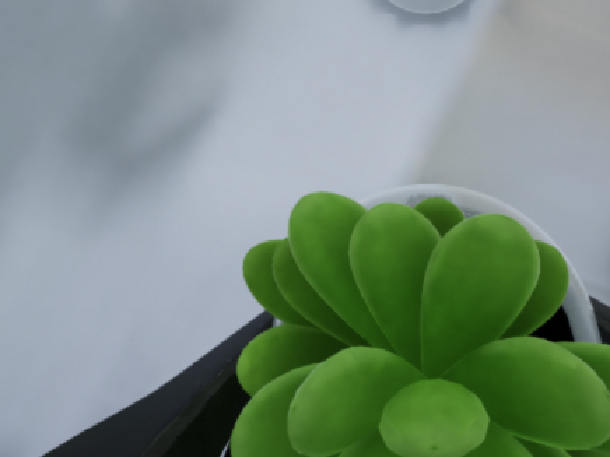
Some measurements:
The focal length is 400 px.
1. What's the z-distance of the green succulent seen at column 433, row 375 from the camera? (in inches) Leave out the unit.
2.2
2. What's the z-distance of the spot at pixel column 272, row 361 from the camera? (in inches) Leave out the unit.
2.7
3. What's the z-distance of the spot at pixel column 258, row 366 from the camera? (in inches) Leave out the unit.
2.7
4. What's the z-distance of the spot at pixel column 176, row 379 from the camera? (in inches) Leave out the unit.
2.9
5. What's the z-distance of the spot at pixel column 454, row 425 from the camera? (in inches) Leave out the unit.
1.4
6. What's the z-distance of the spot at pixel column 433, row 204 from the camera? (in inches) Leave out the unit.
2.5
